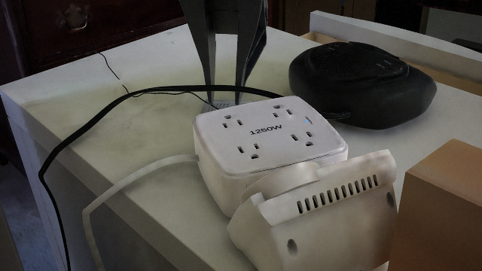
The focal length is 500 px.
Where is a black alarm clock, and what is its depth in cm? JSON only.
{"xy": [383, 105], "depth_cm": 45.1}
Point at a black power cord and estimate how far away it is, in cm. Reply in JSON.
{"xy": [238, 88], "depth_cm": 47.7}
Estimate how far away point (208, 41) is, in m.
0.470
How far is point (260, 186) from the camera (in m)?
0.299
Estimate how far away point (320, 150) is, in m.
0.375
